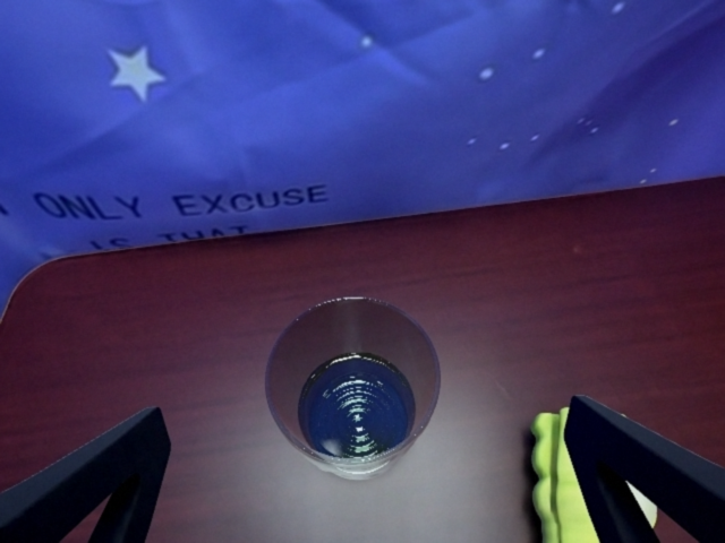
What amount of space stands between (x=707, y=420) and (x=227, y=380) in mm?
305

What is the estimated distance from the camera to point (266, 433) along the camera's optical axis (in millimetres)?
274

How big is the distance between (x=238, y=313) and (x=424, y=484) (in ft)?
0.565

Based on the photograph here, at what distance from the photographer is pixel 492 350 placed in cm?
30.3

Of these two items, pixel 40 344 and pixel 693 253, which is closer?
pixel 40 344

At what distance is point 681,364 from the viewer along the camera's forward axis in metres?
0.293

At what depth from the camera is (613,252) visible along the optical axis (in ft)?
1.142

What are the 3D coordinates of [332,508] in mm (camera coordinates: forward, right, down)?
(249, -17, 134)

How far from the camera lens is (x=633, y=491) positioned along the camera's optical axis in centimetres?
20.3

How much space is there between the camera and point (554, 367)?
0.294m

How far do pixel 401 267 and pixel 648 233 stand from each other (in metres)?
0.205

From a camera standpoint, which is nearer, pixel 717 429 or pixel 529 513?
pixel 529 513

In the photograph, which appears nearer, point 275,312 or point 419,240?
point 275,312

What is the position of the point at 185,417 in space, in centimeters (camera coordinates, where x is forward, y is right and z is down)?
(28.1, -11.3, 9.4)

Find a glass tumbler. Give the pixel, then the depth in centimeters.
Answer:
(350,350), 26.0 centimeters

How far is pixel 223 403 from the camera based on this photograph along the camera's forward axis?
0.286m

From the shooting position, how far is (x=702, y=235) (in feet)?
1.166

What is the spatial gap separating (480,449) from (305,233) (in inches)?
8.29
